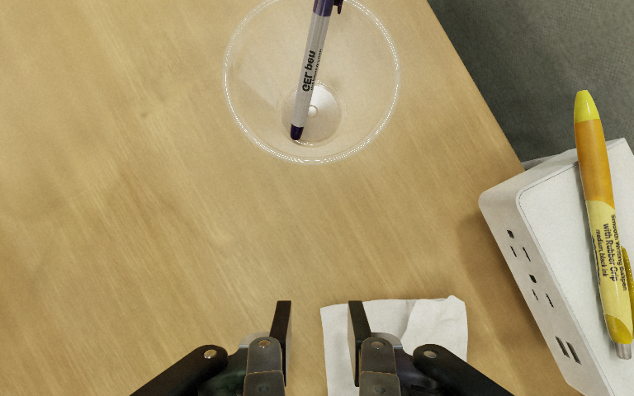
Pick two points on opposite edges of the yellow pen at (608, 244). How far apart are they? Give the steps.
Actual size ≈ 13.8 cm
Edges: (583, 90), (628, 359)
Size in pixels = sqrt((628 - 583)^2 + (359 - 90)^2) = 273 px
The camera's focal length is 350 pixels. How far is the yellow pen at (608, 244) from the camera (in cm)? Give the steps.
Distance from the camera = focal length * actual size / size in pixels = 350 * 13.8 / 273 = 17.7 cm
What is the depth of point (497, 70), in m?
0.368
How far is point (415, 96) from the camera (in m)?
0.270
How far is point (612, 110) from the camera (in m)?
0.278
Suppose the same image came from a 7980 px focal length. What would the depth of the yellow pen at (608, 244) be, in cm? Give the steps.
Distance from the camera = focal length * actual size / size in pixels = 7980 * 13.8 / 273 = 403.4 cm
